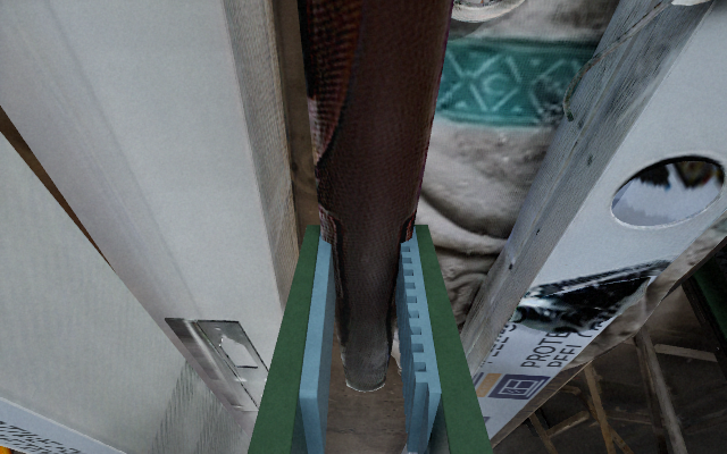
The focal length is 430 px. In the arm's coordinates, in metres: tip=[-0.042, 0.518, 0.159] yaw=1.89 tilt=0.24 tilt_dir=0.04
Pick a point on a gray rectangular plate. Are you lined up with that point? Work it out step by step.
Gray rectangular plate: at (235, 393)
Going straight down, the gripper lands at: (380, 84)
Offset right in the picture ≈ -0.097 m
Offset up in the picture ≈ -0.228 m
Picture right, in the arm's axes = (cos(yaw), sin(yaw)) = (cos(1.89), sin(1.89)) = (-0.314, 0.949)
Picture up, in the arm's axes = (-sin(yaw), cos(yaw)) = (-0.949, -0.314)
Move = offset right × picture right + offset up × picture up = -0.097 × (-0.314, 0.949) + (-0.228) × (-0.949, -0.314) = (0.247, -0.020) m
Target = tip + move = (-0.042, 0.518) + (0.247, -0.020) = (0.205, 0.498) m
Distance to move = √(0.247² + (-0.020)²) = 0.248 m
Lined up (within 0.02 m)? 0.248 ≥ 0.02, so no
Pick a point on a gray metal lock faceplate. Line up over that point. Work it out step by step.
Gray metal lock faceplate: at (255, 373)
Going straight down, the gripper lands at: (380, 84)
Offset right in the picture ≈ -0.076 m
Offset up in the picture ≈ -0.188 m
Picture right, in the arm's axes = (cos(yaw), sin(yaw)) = (cos(1.89), sin(1.89)) = (-0.314, 0.949)
Picture up, in the arm's axes = (-sin(yaw), cos(yaw)) = (-0.949, -0.314)
Move = offset right × picture right + offset up × picture up = -0.076 × (-0.314, 0.949) + (-0.188) × (-0.949, -0.314) = (0.202, -0.013) m
Target = tip + move = (-0.042, 0.518) + (0.202, -0.013) = (0.160, 0.505) m
Distance to move = √(0.202² + (-0.013)²) = 0.202 m
Lined up before moving (within 0.02 m)? 0.202 ≥ 0.02, so no
